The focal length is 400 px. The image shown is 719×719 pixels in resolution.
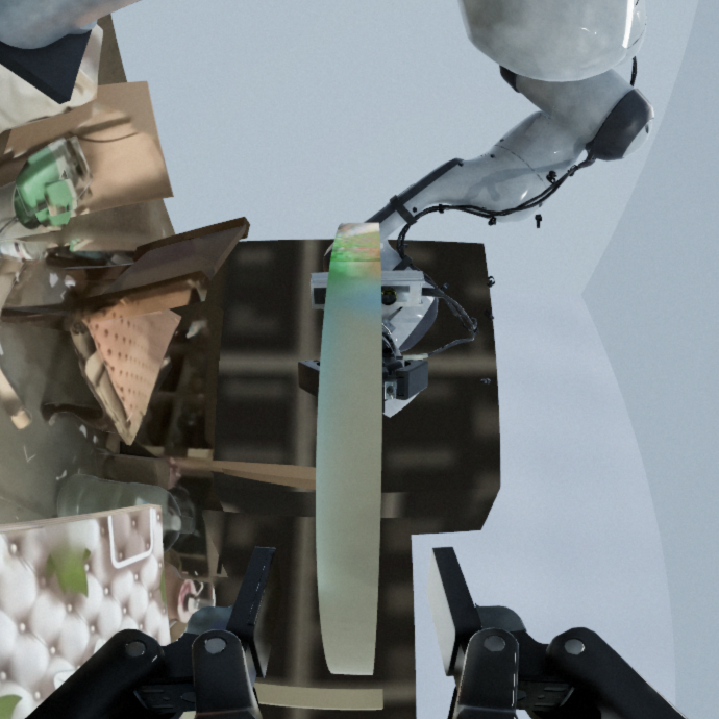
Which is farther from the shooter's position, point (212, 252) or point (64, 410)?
point (64, 410)

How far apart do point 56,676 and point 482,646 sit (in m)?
0.318

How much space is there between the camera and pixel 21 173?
65.2 centimetres

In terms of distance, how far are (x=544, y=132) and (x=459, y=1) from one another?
0.337 m

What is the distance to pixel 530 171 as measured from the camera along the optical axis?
43.9 cm

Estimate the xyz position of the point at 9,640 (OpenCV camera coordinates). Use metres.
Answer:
(-0.221, 0.182, 0.136)

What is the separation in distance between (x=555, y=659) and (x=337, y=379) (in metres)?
0.093

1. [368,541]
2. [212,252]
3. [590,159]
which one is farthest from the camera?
[212,252]

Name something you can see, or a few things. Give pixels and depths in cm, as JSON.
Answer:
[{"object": "container", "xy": [43, 189], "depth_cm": 68.1}]

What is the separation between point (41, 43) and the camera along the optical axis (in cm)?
14.6

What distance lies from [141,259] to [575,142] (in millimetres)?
1255

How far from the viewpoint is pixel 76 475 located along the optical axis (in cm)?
135.6

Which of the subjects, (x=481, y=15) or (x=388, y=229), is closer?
(x=481, y=15)

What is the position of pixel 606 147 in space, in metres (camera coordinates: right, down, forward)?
(0.294, -0.248, 0.360)

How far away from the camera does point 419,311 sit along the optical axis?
533 mm

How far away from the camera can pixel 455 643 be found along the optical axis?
78 mm

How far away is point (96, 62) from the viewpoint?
2.173 ft

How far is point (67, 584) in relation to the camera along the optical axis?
21.2 centimetres
